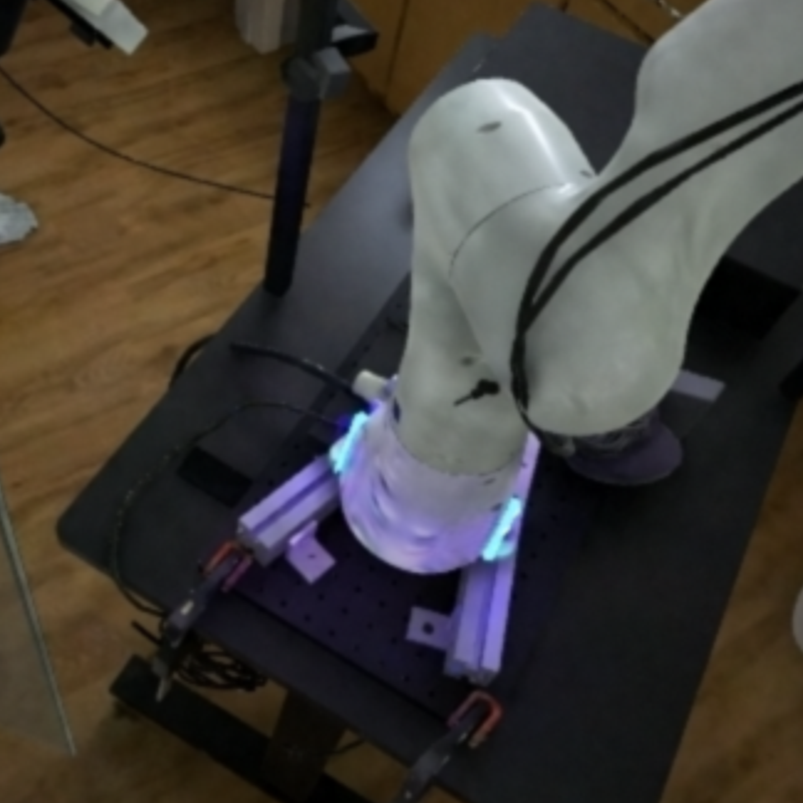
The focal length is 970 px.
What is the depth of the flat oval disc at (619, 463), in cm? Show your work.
Real size ≈ 10.0 cm
Edge pixels: (587, 475), (678, 443)
Size in the image = √((678 − 587)² + (475 − 443)²) = 96 px
Depth = focal length × real size / size in the image = 970 × 10.0 / 96 = 101.0 cm
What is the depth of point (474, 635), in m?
0.839
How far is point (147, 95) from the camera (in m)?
2.410
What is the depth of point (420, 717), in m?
0.853
